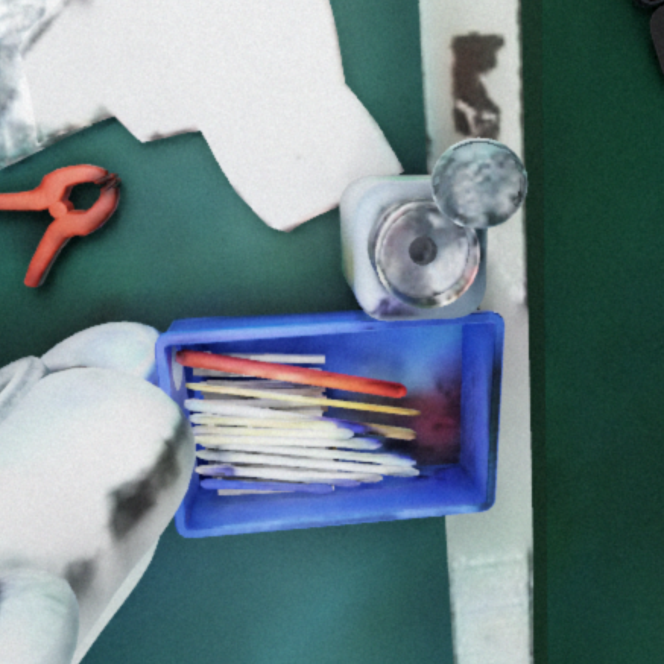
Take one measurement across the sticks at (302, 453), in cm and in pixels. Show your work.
Actual size ≈ 3.4 cm
Endpoints: (300, 492), (305, 420)
Size in pixels = √((305 − 300)² + (492 − 420)²) = 72 px
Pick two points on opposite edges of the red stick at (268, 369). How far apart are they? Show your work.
Actual size ≈ 10.1 cm
Endpoints: (176, 356), (407, 391)
Size in pixels = √((407 − 176)² + (391 − 356)²) = 234 px
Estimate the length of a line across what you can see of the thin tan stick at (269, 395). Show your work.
Actual size ≈ 10.5 cm
Endpoints: (185, 385), (420, 413)
Size in pixels = √((420 − 185)² + (413 − 385)²) = 237 px
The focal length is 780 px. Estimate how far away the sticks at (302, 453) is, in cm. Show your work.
Depth = focal length × actual size ÷ size in pixels = 780 × 3.4 ÷ 72 = 36.8 cm
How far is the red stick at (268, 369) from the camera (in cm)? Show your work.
Depth = focal length × actual size ÷ size in pixels = 780 × 10.1 ÷ 234 = 33.7 cm
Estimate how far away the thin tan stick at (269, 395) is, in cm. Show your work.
Depth = focal length × actual size ÷ size in pixels = 780 × 10.5 ÷ 237 = 34.6 cm
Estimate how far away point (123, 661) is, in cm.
39.8
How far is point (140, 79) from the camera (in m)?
0.320
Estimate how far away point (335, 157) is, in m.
0.341
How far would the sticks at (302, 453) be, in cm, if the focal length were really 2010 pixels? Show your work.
Depth = focal length × actual size ÷ size in pixels = 2010 × 3.4 ÷ 72 = 94.9 cm
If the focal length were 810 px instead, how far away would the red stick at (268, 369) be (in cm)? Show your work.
Depth = focal length × actual size ÷ size in pixels = 810 × 10.1 ÷ 234 = 35.0 cm
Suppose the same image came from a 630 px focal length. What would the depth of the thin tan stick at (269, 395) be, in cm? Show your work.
Depth = focal length × actual size ÷ size in pixels = 630 × 10.5 ÷ 237 = 27.9 cm
